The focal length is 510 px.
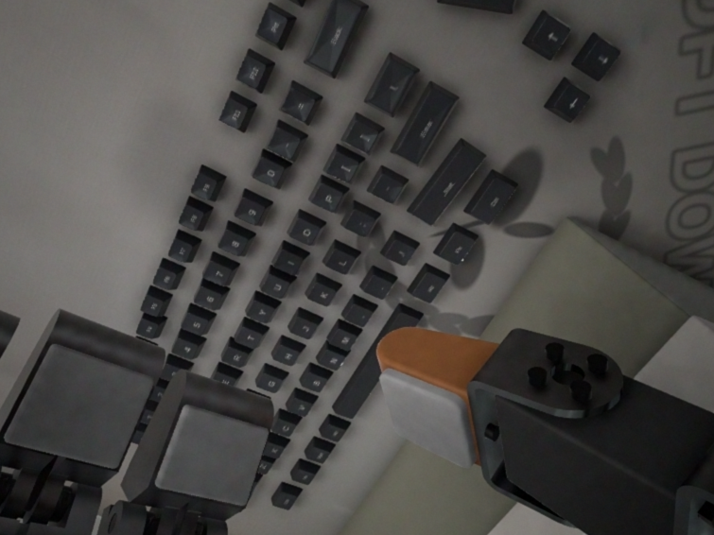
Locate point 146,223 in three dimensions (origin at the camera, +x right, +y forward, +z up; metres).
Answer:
(-0.120, 0.282, 0.025)

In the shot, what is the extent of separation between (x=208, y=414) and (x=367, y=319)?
0.593 ft

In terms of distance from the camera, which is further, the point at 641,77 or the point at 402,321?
the point at 402,321

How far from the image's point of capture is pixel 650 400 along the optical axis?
100 millimetres

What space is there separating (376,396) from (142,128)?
221mm

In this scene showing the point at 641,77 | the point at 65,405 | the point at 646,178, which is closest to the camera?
the point at 65,405

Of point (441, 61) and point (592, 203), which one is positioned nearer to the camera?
point (441, 61)

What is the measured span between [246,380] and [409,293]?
12.5 centimetres

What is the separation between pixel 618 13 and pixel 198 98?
0.208 m

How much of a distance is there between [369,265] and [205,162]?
109mm

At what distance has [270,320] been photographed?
31.1 cm

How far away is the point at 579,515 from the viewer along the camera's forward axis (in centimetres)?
10.7

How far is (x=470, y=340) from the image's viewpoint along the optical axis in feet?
0.425

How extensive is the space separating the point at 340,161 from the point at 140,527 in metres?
0.188

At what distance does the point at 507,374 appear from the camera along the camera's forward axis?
0.357 ft

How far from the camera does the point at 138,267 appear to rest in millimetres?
294

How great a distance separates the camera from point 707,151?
27.9cm

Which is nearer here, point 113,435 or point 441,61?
point 113,435

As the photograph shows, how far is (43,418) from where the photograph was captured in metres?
0.113

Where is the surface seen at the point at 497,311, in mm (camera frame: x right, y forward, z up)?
(87, 319, -27)

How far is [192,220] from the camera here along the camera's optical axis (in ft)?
0.902

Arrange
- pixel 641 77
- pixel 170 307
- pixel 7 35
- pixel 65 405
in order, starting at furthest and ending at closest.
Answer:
pixel 170 307
pixel 641 77
pixel 7 35
pixel 65 405

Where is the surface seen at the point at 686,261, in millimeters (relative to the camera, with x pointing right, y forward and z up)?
(193, 309, 4)
